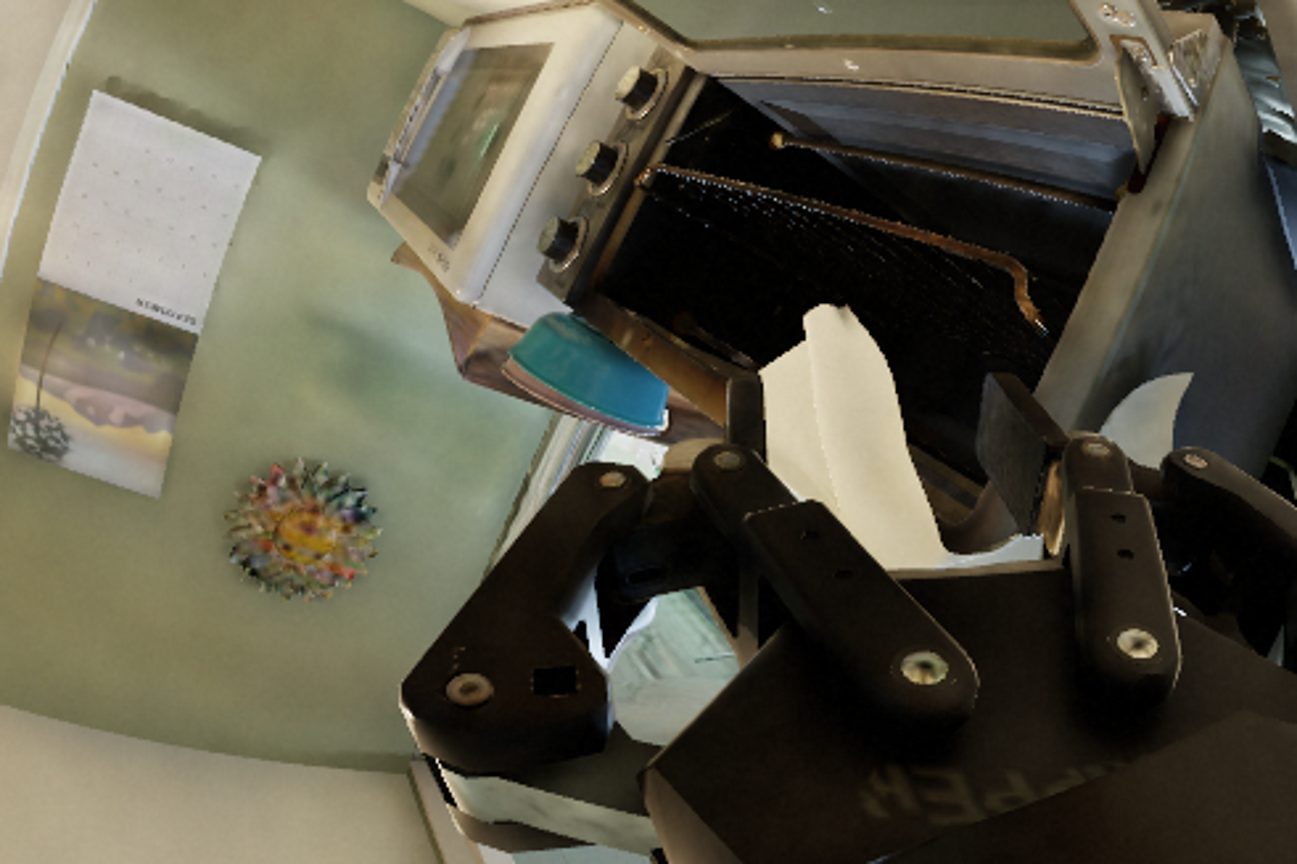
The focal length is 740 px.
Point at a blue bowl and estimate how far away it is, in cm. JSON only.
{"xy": [566, 358], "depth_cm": 44.0}
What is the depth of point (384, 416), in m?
1.204
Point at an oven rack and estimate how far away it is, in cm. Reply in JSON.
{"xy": [1018, 289], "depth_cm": 23.2}
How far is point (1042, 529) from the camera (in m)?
0.133
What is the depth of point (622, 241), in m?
0.484
